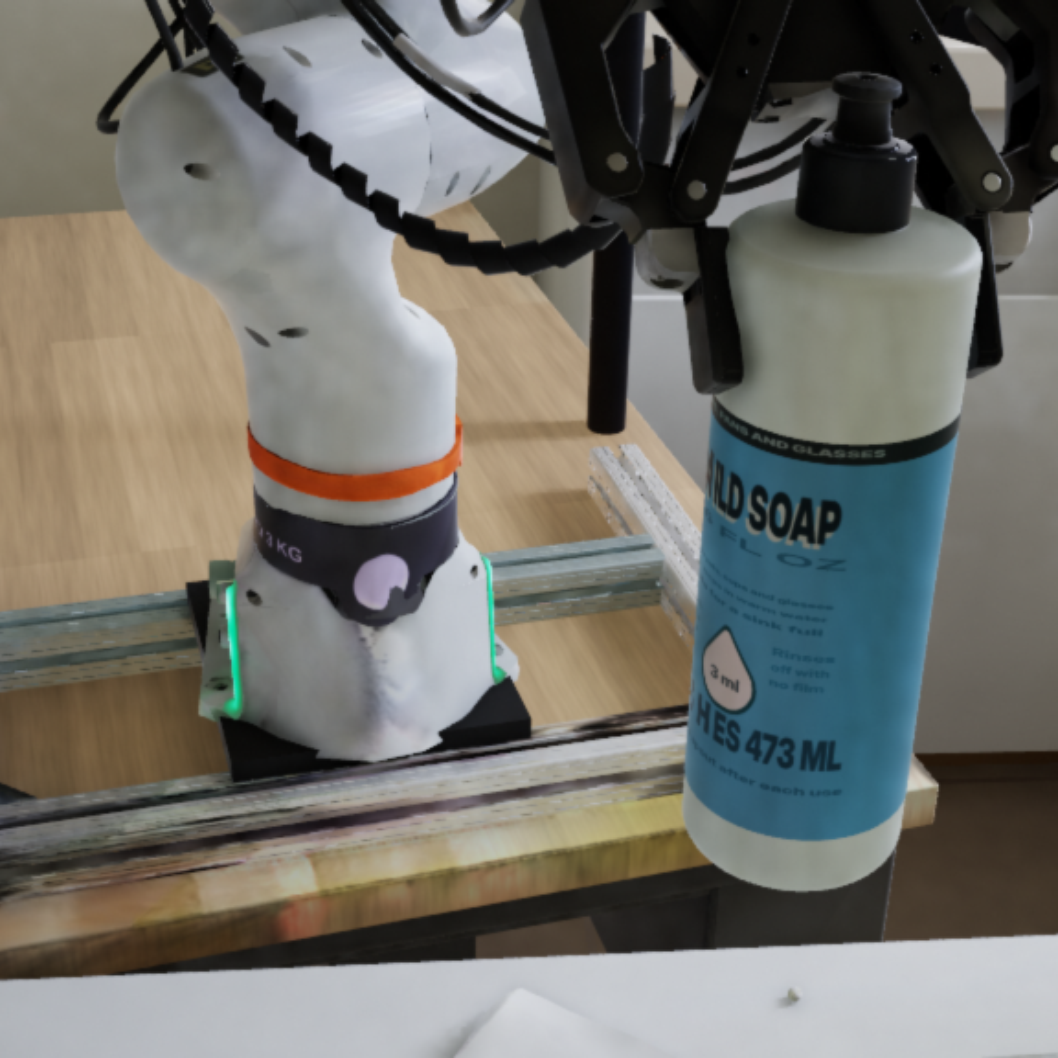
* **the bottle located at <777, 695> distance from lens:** 18.4 in
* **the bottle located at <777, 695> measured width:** 2.3 in
